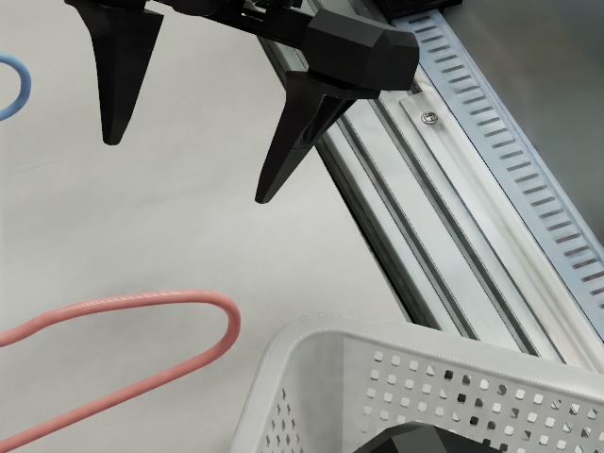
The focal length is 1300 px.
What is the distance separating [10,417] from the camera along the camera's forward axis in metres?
0.764

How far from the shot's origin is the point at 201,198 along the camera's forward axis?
0.875 meters

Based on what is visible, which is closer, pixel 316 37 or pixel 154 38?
pixel 316 37

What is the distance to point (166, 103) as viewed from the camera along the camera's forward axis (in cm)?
92.7

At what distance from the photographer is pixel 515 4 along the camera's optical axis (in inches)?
39.67

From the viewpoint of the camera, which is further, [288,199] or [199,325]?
[288,199]

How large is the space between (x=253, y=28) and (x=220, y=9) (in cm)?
2.0

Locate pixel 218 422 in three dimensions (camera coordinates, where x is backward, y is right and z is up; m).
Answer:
(-0.770, -0.049, -0.116)

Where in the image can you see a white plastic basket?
[310,365]

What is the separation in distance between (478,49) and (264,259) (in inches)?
9.98

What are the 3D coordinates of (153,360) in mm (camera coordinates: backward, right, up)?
(-794, -91, -82)

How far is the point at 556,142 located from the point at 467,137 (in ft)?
0.206

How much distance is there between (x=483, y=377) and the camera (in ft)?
2.217

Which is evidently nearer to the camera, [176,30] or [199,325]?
[199,325]

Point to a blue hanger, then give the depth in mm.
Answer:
(8, 113), 503 mm

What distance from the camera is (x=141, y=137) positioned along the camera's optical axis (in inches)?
35.66

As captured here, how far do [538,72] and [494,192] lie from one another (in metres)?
0.129

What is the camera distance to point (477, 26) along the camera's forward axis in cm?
98.9

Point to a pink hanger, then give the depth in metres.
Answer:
(109, 400), 0.392 metres

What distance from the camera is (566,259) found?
854 mm
